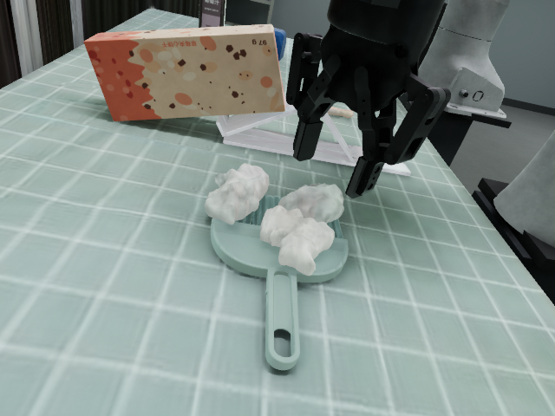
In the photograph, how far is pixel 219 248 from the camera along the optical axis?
0.30m

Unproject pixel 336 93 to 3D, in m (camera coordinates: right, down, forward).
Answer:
(0.047, -0.091, 0.307)

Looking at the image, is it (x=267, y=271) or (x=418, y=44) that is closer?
(x=418, y=44)

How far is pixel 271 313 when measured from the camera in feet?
0.85

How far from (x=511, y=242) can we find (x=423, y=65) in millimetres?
540

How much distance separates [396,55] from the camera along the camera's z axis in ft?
0.87

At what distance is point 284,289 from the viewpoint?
28.6 cm

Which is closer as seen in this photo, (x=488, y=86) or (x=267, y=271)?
(x=267, y=271)

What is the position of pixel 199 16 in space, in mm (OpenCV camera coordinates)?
(-186, -457, 927)

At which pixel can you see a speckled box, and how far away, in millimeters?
(128, 68), 433 millimeters

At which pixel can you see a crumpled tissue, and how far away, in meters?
[244,197], 0.338 meters

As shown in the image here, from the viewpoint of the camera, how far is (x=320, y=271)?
0.31 m

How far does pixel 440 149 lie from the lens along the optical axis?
34.75 inches

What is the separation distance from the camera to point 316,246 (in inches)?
11.96

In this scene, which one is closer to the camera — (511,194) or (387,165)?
(511,194)

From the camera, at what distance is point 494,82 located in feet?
2.66

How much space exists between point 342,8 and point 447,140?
702 mm

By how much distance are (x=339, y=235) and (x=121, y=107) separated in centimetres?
29.8

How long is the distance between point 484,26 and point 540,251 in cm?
54.6
